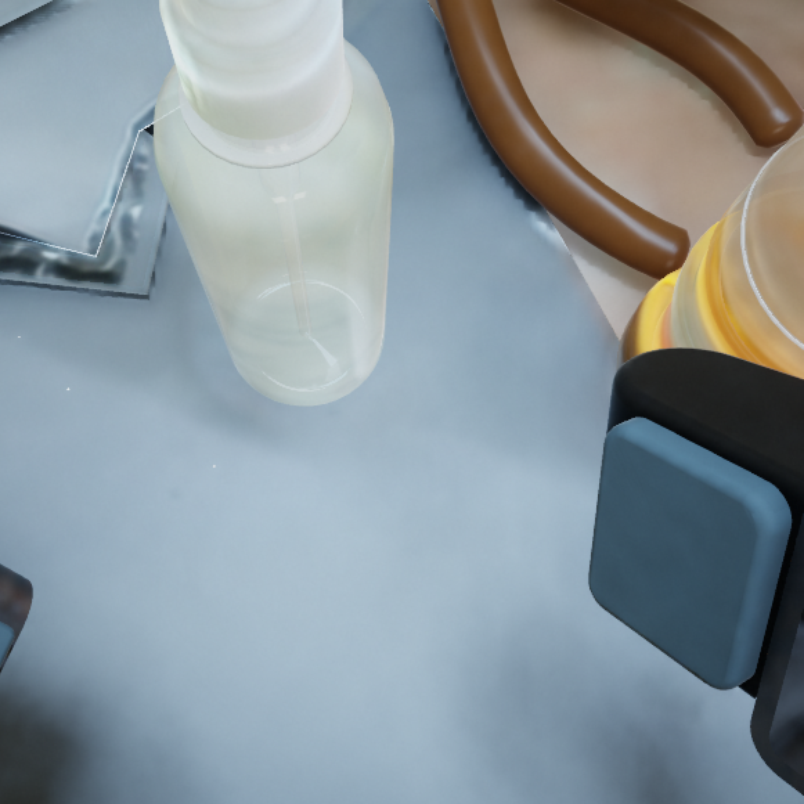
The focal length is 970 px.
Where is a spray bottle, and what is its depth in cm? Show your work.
Location: (303, 260)
Opposite edges: (169, 202), (391, 202)
Size in pixels = 391 - 169 = 222 px
Physical size: about 3.1 cm
Distance = focal length * physical size / size in pixels = 970 * 3.1 / 222 = 13.5 cm
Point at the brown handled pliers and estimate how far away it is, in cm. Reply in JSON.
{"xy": [478, 44], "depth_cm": 21.4}
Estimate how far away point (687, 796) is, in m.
0.183
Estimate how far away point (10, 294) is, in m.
0.211
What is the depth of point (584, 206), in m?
0.204
